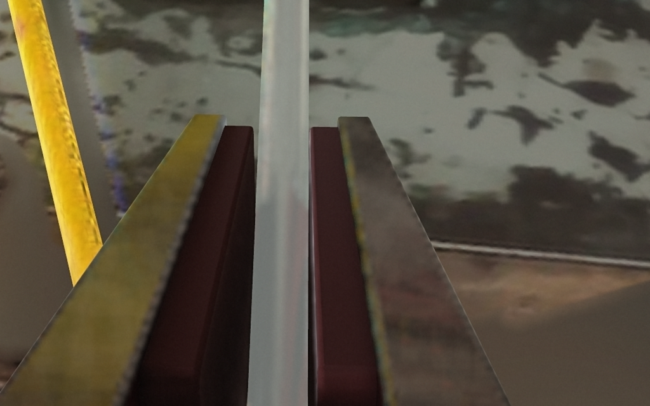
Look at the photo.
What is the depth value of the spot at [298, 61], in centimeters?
About 8.2 cm.
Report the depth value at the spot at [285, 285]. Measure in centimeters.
Maybe 6.9 cm.
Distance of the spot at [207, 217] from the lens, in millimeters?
Somewhere near 49 mm.
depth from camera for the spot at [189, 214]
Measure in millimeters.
About 49 mm from the camera.
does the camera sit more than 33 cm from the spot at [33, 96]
No
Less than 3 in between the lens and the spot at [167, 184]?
Yes
